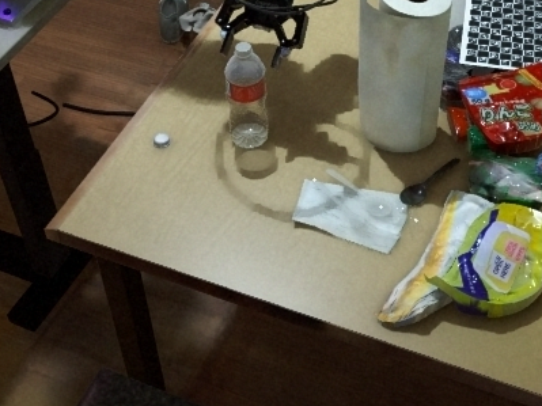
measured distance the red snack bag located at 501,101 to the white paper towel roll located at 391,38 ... 0.27 m
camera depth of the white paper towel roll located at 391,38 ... 1.43 m
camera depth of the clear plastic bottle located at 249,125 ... 1.57 m
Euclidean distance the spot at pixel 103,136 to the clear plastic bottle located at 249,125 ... 1.27 m
